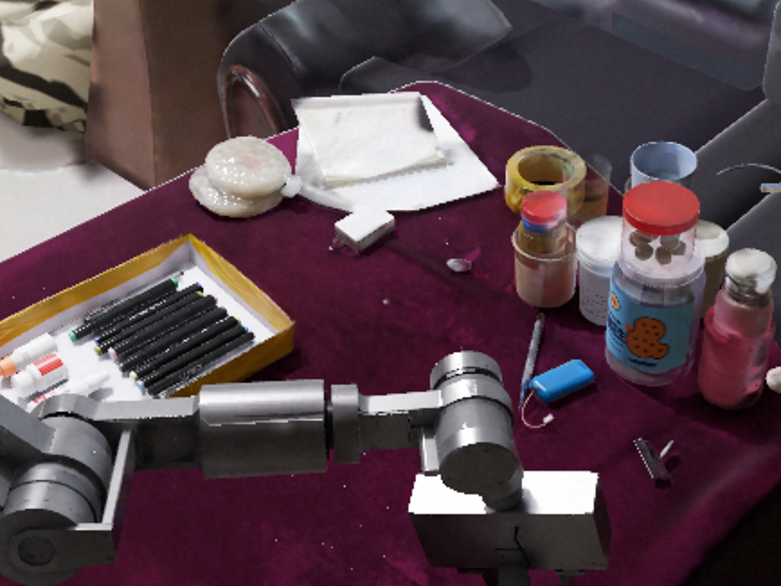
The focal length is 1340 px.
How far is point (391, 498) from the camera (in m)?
1.446
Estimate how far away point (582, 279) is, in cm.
164.0
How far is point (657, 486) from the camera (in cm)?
146.4
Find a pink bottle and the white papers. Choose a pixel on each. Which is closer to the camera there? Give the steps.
Pink bottle: pixel (744, 322), depth ~ 147.4 cm
White papers: pixel (465, 178), depth ~ 189.0 cm
Depths: 147.4 < 189.0
Closer to the camera: pink bottle
